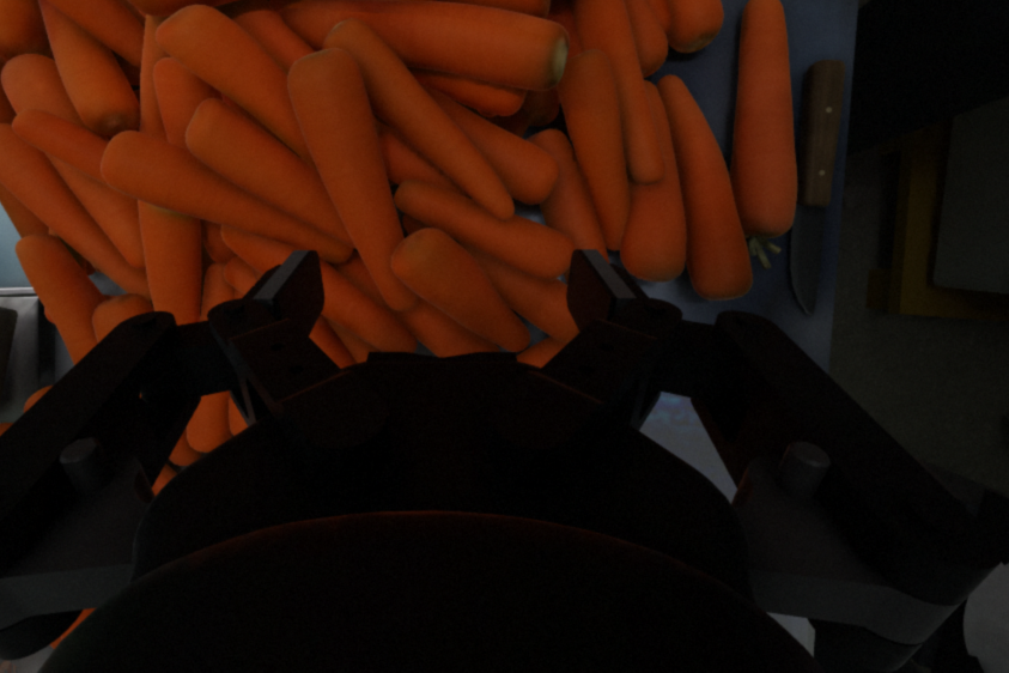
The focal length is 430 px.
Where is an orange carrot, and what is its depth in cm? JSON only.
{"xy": [465, 26], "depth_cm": 27.0}
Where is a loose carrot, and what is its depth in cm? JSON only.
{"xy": [765, 199], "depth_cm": 32.3}
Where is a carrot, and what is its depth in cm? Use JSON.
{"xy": [166, 181], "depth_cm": 28.3}
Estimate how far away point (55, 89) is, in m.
0.35
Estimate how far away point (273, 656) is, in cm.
2.2
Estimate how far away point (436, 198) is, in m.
0.32
